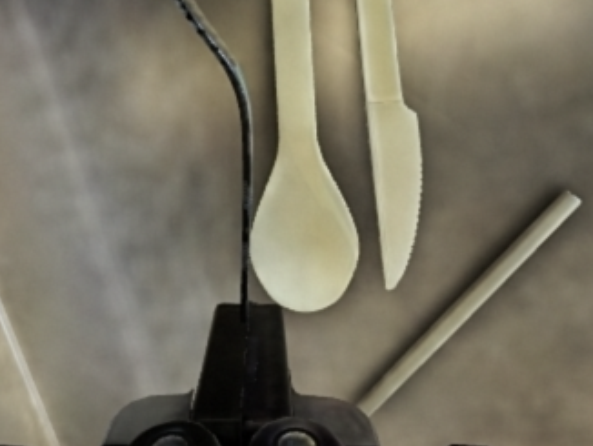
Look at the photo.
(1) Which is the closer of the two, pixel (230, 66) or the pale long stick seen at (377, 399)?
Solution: Pixel (230, 66)
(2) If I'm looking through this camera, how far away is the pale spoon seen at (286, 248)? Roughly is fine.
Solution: About 19 cm
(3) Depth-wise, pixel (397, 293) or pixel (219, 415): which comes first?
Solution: Pixel (219, 415)
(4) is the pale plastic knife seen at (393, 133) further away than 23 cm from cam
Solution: Nope
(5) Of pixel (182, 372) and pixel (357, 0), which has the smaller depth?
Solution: Pixel (357, 0)
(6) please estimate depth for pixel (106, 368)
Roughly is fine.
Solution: About 21 cm
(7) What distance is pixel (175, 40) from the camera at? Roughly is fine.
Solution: About 17 cm
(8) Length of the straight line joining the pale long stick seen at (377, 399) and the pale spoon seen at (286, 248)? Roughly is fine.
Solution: About 7 cm
